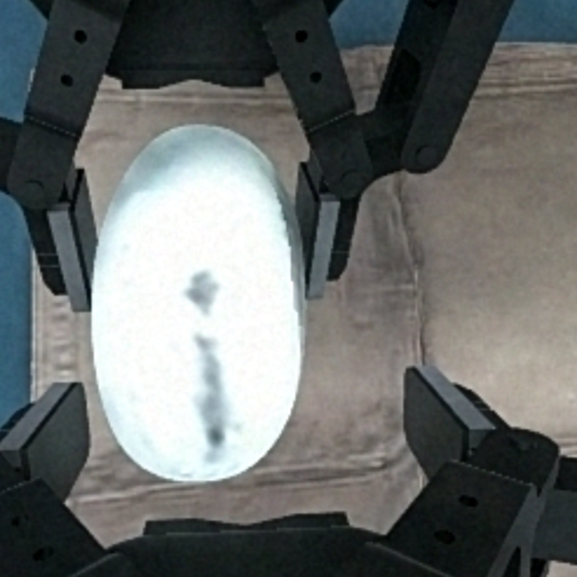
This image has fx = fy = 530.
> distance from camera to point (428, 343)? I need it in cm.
Roughly 31.6 cm.
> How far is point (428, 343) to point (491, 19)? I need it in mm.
It's about 224 mm.
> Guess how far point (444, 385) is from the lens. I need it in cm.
Point (444, 385) sits about 12.7 cm away.
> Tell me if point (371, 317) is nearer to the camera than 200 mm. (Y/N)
N
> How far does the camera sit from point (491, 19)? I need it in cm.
Around 11.4 cm.
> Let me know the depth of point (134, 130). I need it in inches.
Point (134, 130) sits about 12.2 in away.
